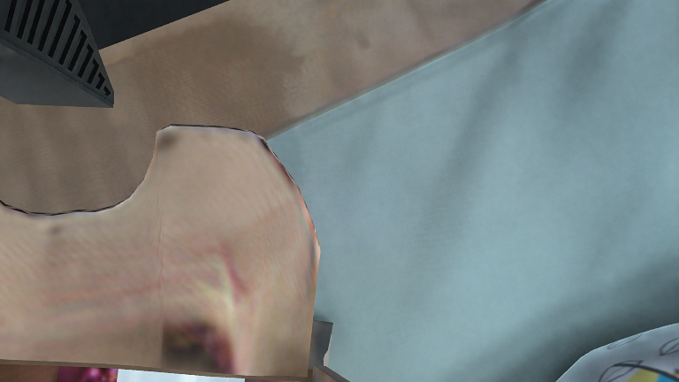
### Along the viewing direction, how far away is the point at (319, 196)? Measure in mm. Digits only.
303

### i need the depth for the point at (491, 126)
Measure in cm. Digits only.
30.9

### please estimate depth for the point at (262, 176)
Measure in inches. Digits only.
5.6

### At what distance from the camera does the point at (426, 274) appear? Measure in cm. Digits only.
30.1

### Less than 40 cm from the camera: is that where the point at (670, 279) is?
yes

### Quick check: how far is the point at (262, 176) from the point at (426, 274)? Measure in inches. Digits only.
6.8

